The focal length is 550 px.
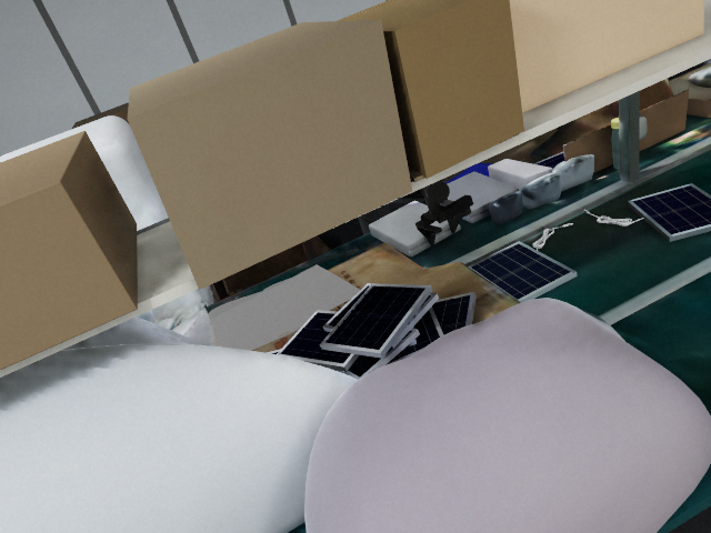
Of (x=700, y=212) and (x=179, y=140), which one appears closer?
(x=179, y=140)

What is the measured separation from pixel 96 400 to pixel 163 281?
0.210 metres

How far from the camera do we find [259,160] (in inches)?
30.89

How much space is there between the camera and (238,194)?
79.2cm

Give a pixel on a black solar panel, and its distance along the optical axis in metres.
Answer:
[361,324], 1.196 metres

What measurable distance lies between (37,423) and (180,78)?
595 millimetres

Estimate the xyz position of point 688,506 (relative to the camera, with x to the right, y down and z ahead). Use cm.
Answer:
(46.2, 33.4, 76.8)

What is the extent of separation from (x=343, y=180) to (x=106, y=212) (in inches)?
15.66

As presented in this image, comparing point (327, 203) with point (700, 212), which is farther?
point (700, 212)

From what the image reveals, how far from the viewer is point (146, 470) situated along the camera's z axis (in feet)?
2.670

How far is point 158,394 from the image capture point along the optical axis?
0.857 meters

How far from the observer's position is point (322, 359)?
47.05 inches

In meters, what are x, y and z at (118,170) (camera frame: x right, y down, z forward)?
(-0.629, -0.255, 1.467)

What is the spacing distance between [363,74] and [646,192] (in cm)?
107.4

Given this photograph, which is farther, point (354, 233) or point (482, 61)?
point (354, 233)

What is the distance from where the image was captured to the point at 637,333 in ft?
3.518

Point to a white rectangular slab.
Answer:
(402,240)

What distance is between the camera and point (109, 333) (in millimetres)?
1048

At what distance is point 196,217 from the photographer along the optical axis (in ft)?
2.566
